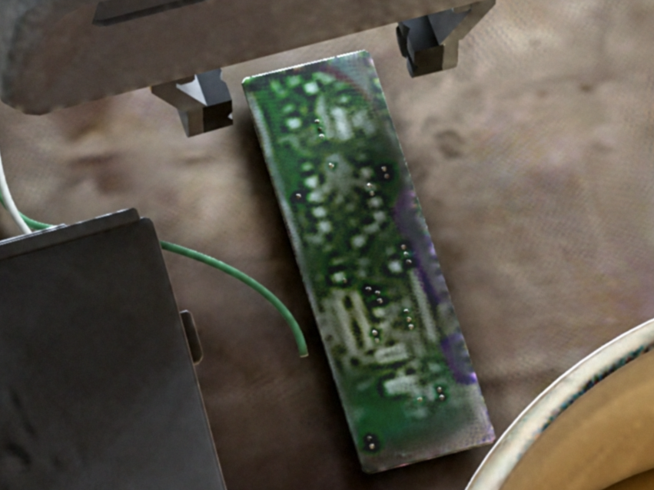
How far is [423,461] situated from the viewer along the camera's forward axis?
3.972ft

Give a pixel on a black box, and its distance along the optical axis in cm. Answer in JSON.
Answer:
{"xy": [82, 351], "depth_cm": 114.9}

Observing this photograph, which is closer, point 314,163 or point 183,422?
point 183,422

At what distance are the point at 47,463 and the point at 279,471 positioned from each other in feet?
0.315

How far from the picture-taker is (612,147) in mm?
1254

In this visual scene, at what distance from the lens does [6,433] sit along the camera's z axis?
1138 millimetres

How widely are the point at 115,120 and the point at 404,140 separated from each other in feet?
0.300

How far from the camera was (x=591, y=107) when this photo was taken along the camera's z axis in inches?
49.58

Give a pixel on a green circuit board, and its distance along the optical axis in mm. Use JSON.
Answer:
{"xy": [321, 162], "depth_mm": 1239}

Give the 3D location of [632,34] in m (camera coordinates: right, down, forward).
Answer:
(0.098, -0.067, 1.270)

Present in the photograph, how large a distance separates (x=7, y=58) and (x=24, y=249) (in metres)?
0.059

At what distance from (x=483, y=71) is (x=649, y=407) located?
21.3 centimetres

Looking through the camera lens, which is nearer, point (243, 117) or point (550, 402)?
point (550, 402)

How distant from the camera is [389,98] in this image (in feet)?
4.126

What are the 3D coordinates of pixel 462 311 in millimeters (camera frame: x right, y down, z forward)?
(42, 21, 1230)

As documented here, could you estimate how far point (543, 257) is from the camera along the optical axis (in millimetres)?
1239

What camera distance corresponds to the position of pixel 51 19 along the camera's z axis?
111.4 cm

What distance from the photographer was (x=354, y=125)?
124.4 centimetres

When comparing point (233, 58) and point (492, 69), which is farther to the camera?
point (492, 69)
